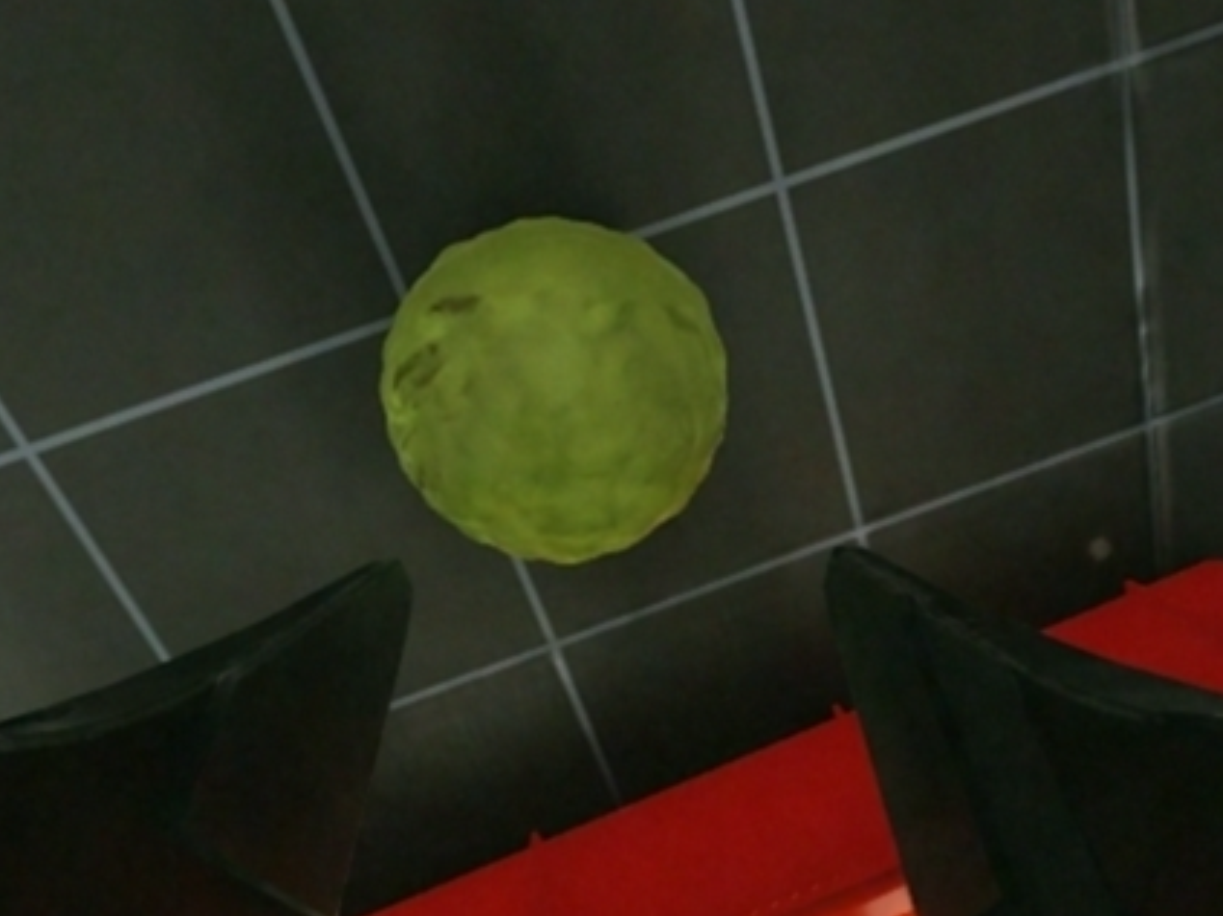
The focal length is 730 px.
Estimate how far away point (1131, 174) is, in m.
0.210
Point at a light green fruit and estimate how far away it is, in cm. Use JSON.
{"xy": [588, 339], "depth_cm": 13.1}
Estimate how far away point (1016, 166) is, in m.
0.204
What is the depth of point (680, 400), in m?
0.142
